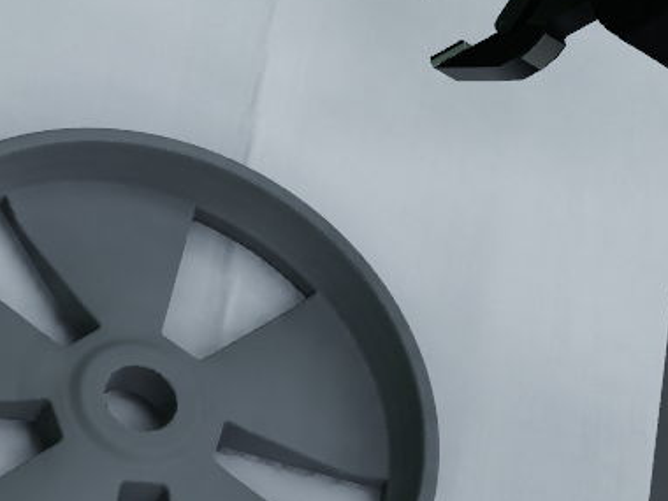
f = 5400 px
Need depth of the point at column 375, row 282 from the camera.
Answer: roughly 2.54 m
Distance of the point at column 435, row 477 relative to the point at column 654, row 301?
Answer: roughly 0.20 m
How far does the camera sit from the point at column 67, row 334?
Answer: roughly 2.52 m
